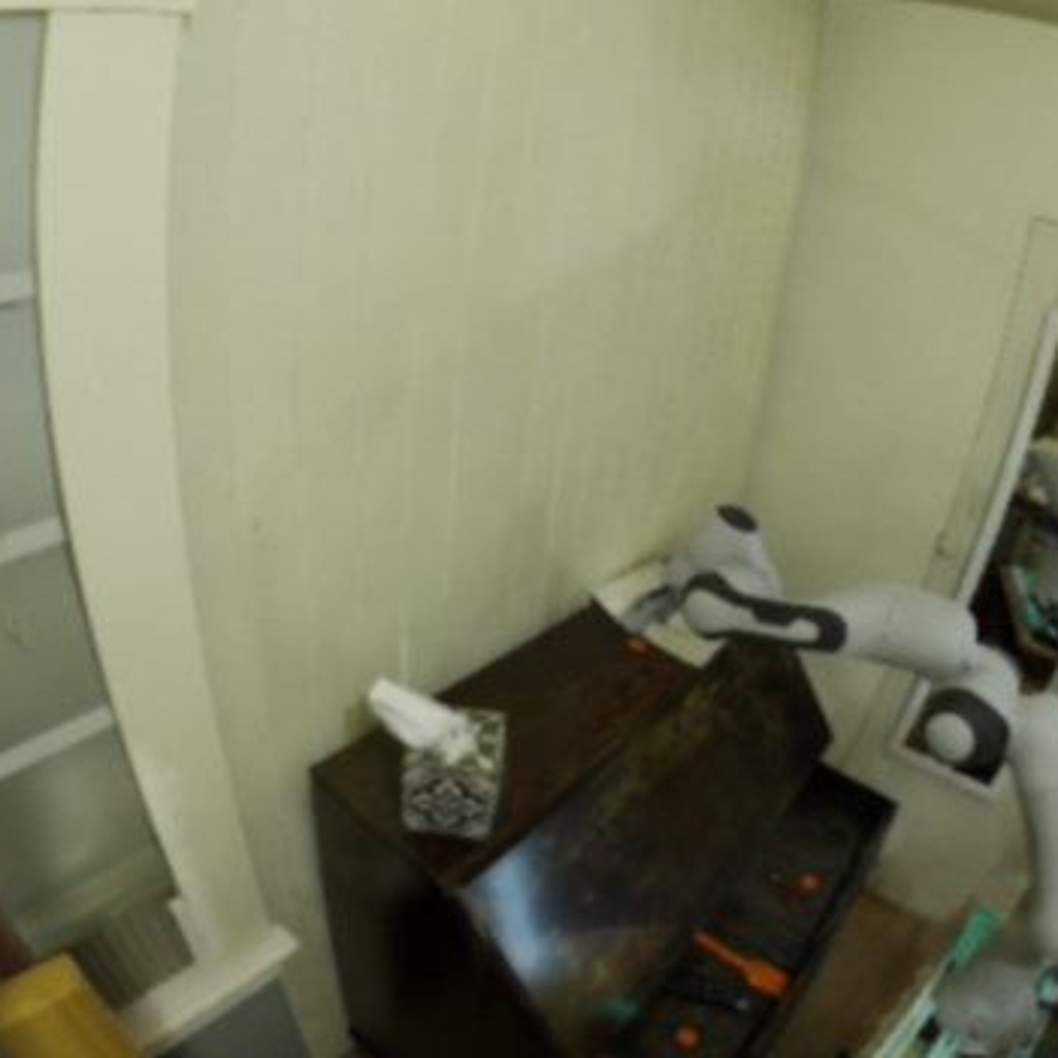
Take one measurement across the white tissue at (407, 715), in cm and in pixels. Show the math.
Actual size ~ 9.6 cm
Edges: (368, 696), (441, 732)
Size in the image = sqrt((441 - 368)**2 + (732 - 696)**2) = 81 px
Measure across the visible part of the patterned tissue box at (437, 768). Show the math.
Actual size ~ 11.8 cm
Edges: (402, 763), (501, 778)
Size in the image = sqrt((501 - 402)**2 + (778 - 763)**2) = 100 px
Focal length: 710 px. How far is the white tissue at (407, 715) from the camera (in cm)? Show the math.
Depth = focal length * actual size / size in the image = 710 * 9.6 / 81 = 84.1 cm
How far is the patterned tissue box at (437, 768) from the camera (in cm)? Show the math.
Depth = focal length * actual size / size in the image = 710 * 11.8 / 100 = 83.8 cm
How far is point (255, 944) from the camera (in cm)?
96.8
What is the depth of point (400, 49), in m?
0.595
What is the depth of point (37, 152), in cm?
37.7
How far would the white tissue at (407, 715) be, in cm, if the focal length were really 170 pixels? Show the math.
Depth = focal length * actual size / size in the image = 170 * 9.6 / 81 = 20.1 cm
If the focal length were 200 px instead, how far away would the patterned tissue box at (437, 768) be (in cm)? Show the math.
Depth = focal length * actual size / size in the image = 200 * 11.8 / 100 = 23.6 cm
